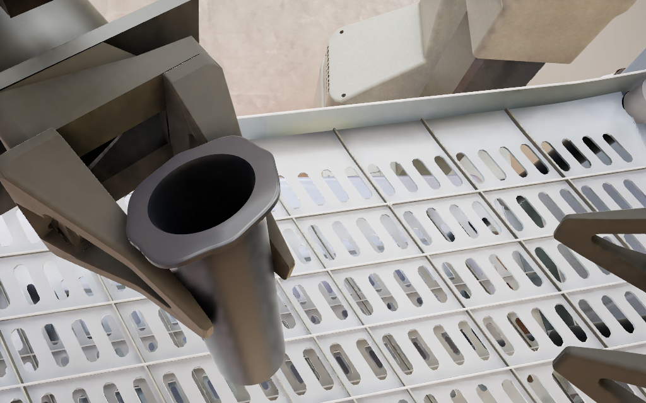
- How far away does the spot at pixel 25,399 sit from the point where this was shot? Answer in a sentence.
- In camera coordinates, the spot at pixel 25,399 has a depth of 32.0 centimeters.
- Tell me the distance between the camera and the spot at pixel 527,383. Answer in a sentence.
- The z-distance from the camera to the spot at pixel 527,383 is 35.5 centimeters.
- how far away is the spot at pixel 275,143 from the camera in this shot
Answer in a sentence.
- Along the camera's viewing axis, the spot at pixel 275,143 is 41.2 centimeters out.
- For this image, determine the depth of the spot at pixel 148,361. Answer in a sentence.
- The spot at pixel 148,361 lies at roughly 34.0 centimeters from the camera.
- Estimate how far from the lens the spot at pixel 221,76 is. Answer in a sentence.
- The distance between the lens and the spot at pixel 221,76 is 19.0 centimeters.
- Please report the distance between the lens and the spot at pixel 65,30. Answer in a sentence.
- The distance from the camera to the spot at pixel 65,30 is 18.8 centimeters.
